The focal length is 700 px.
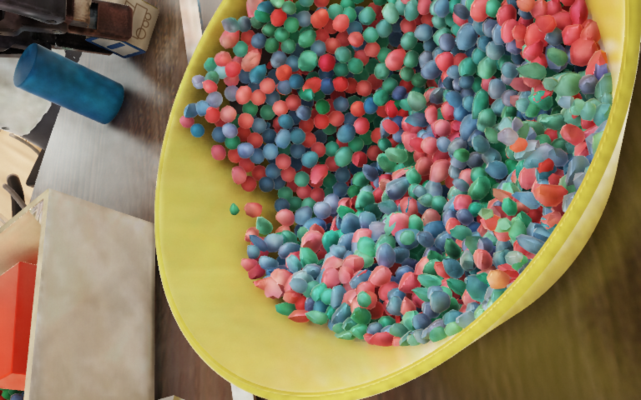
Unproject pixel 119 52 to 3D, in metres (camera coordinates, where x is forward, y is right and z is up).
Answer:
(0.459, -0.131, 0.097)

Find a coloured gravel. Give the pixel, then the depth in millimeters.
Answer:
[338, 294], 230 millimeters

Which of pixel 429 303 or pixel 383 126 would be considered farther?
pixel 383 126

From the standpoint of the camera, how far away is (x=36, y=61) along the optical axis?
410mm

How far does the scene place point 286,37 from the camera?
0.264 meters

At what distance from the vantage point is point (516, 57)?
0.725 feet

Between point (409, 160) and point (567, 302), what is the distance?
0.077 metres

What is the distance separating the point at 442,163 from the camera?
9.51 inches

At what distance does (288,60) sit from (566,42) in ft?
0.350

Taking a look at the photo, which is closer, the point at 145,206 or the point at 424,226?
the point at 424,226

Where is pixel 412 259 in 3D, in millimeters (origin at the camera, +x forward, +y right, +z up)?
(230, 30, -20)

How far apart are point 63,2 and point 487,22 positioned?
25.6 cm

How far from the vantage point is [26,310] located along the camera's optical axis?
1.180 ft

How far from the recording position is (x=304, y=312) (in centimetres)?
23.4

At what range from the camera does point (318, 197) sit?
27.2cm

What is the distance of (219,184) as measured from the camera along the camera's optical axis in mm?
268

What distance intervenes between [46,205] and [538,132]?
23.5 centimetres
